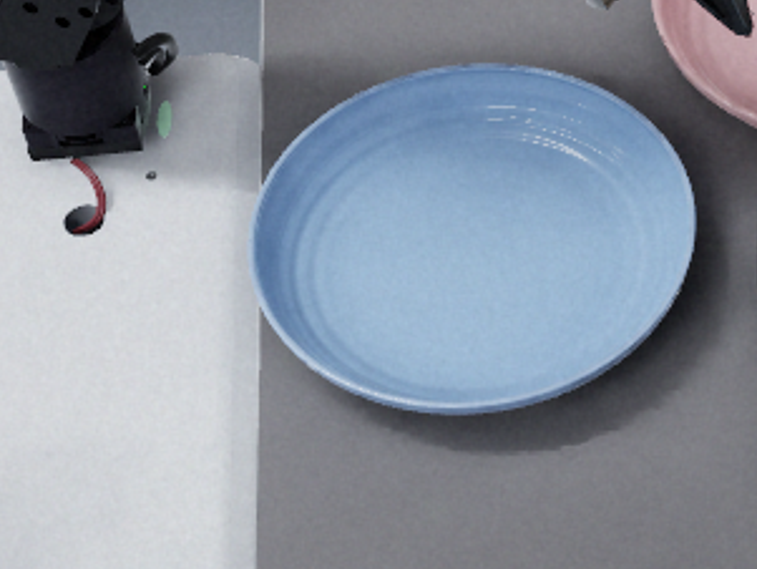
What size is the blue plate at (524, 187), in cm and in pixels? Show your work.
Physical size: about 19.9 cm
Opposite edges: (249, 261), (696, 216)
Apparent size = sqrt((696 - 249)^2 + (261 - 216)^2) = 449 px
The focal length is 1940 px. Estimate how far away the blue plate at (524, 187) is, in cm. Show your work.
Distance = focal length * physical size / apparent size = 1940 * 19.9 / 449 = 86.0 cm
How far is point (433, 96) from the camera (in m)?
0.92
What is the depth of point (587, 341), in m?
0.85
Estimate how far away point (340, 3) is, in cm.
98.0
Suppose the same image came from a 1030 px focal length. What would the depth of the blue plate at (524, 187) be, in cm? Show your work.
Distance = focal length * physical size / apparent size = 1030 * 19.9 / 449 = 45.7 cm
